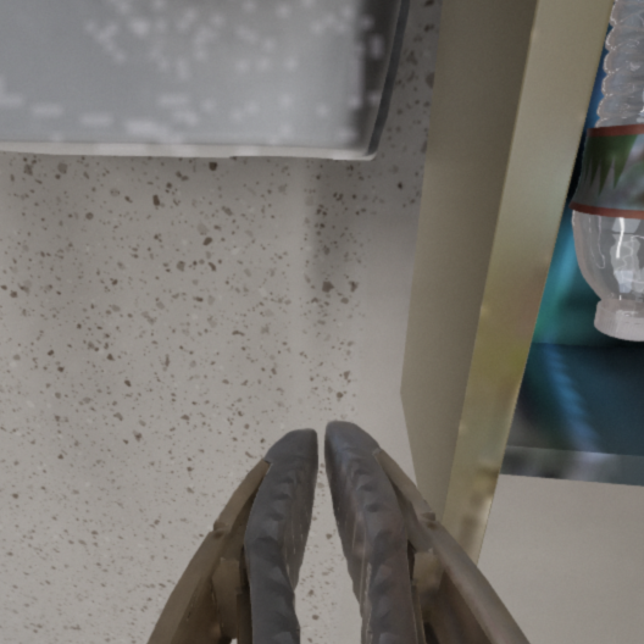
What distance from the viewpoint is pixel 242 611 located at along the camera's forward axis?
3.35 inches

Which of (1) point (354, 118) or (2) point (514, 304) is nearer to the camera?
(2) point (514, 304)

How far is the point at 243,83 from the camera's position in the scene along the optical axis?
251 millimetres

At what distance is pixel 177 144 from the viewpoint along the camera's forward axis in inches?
10.92

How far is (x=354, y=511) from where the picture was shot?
100 millimetres

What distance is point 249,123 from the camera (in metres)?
0.26

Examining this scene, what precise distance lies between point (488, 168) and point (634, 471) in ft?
0.48

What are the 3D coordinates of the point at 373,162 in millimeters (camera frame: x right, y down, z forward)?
(73, -229, 528)

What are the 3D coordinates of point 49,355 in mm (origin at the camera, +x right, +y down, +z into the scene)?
(-513, 59, 716)

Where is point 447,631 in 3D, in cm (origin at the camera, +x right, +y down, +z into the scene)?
(2.8, 6.9, 9.3)

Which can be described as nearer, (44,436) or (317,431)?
(317,431)

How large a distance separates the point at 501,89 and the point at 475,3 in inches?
2.36

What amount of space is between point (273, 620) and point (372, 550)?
0.02 m

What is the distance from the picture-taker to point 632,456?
16.8cm

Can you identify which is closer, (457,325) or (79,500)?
(457,325)

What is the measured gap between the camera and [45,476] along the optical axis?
2.796 feet

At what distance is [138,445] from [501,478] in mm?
710

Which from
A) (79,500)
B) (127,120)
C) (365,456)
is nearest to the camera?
(365,456)

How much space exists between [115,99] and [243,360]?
48.1cm

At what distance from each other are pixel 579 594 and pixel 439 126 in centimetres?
105.2

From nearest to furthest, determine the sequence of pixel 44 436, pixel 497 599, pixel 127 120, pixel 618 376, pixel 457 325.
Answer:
pixel 497 599, pixel 457 325, pixel 618 376, pixel 127 120, pixel 44 436

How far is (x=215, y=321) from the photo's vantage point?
0.66 m

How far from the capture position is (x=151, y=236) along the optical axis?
601 millimetres
